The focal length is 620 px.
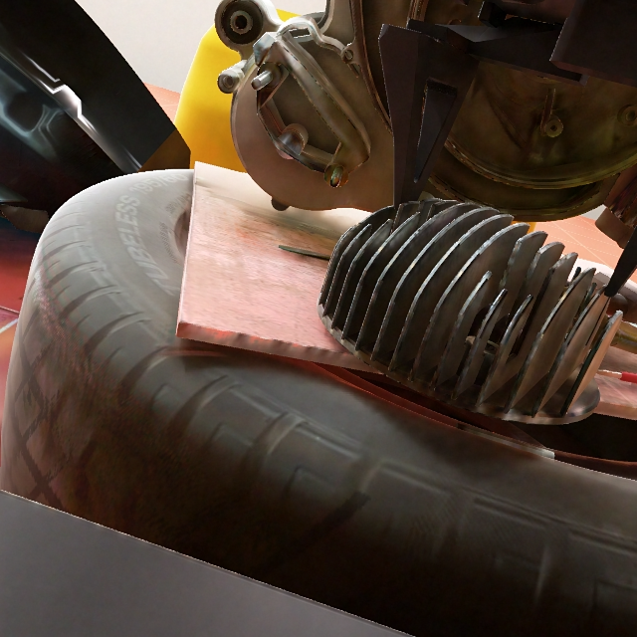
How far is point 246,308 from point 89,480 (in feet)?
0.316

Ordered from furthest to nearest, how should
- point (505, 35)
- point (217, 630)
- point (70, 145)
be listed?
point (70, 145) → point (505, 35) → point (217, 630)

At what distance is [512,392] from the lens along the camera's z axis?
225 millimetres

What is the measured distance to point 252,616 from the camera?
0.103 m

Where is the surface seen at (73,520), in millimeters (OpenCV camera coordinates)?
(-44, 36, 111)

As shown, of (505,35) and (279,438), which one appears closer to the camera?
(279,438)

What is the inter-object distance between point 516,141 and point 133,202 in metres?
0.247

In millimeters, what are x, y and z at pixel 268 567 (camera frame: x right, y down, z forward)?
(-17, 87, 214)

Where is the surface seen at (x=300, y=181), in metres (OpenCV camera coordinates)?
(-0.013, -0.094, 0.424)

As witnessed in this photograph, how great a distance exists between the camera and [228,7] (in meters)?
0.435

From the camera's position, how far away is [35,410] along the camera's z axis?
287 mm

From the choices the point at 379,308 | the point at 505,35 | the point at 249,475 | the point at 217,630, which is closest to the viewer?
the point at 217,630

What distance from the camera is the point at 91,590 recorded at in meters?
0.099

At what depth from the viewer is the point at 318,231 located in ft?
1.431

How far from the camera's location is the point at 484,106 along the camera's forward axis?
37.4 centimetres

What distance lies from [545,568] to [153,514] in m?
0.140

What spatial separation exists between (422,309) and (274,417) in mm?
68

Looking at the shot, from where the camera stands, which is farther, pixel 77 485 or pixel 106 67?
pixel 106 67

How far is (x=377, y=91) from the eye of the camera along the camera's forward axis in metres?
0.375

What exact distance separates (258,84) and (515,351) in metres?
0.200

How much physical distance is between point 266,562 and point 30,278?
214 millimetres

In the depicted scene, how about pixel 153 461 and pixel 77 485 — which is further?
pixel 77 485

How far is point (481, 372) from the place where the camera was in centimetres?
23.8
